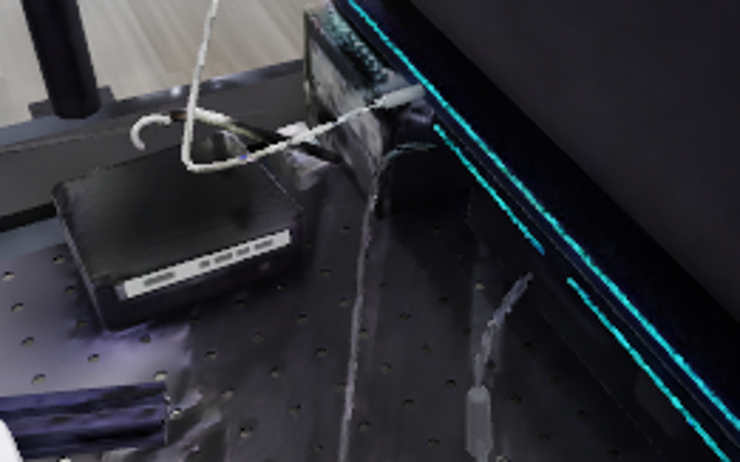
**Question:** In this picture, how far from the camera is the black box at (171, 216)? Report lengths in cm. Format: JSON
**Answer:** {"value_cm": 48.3}

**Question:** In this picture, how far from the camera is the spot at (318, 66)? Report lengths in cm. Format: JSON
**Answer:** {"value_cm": 54.2}

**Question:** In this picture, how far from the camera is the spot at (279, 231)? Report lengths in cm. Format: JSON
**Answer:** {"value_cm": 47.8}

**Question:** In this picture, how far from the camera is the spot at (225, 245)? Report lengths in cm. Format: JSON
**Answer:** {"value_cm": 46.8}

